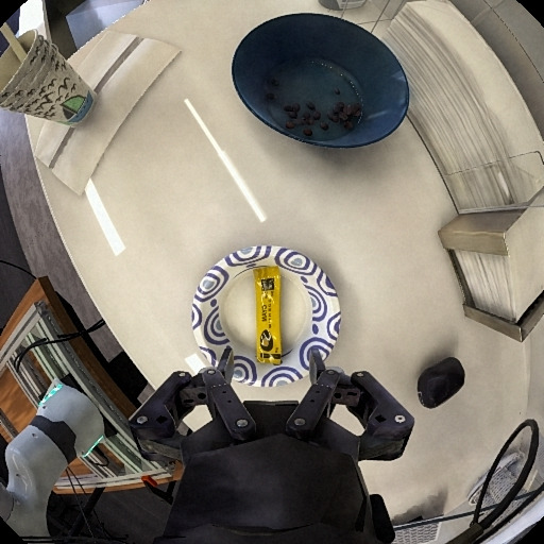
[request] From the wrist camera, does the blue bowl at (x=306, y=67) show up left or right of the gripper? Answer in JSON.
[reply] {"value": "right"}
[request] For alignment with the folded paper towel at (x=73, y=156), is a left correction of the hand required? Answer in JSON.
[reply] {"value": true}
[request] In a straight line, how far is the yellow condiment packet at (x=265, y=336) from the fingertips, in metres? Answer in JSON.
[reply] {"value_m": 0.061}
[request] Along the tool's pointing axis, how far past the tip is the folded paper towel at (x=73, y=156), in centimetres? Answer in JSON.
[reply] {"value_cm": 6.7}
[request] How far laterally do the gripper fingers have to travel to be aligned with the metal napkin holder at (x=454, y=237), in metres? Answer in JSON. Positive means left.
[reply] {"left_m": -0.213}
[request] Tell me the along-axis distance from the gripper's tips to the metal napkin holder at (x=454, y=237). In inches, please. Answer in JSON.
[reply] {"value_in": 2.1}
